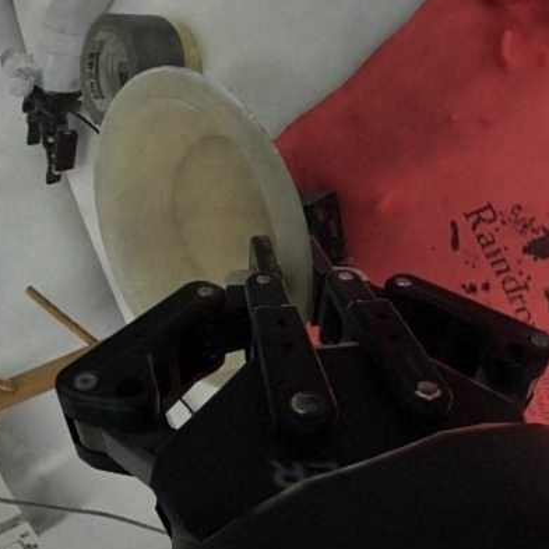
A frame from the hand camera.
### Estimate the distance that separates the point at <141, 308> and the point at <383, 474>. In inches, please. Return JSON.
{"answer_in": 8.4}

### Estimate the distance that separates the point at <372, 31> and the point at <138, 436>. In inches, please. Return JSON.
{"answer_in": 9.9}

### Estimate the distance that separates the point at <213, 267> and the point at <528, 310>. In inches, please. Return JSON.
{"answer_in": 7.6}

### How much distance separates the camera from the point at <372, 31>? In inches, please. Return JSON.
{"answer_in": 8.8}

